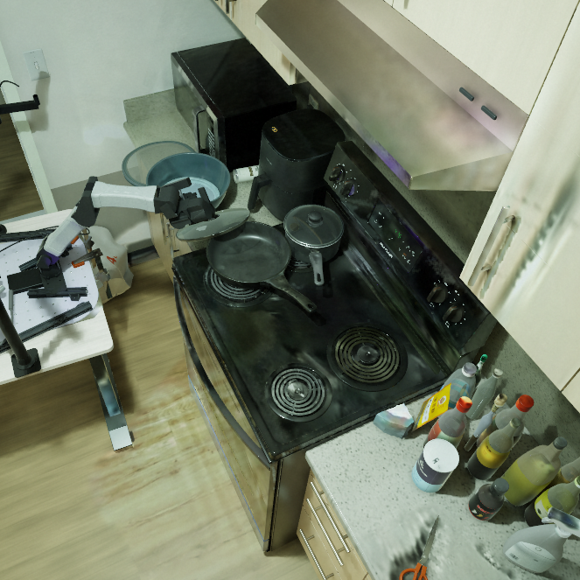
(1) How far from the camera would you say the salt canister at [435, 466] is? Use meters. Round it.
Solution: Approx. 1.4 m.
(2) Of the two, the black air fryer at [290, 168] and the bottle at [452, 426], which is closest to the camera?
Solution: The bottle.
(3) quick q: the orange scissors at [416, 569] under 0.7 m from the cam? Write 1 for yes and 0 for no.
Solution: 0
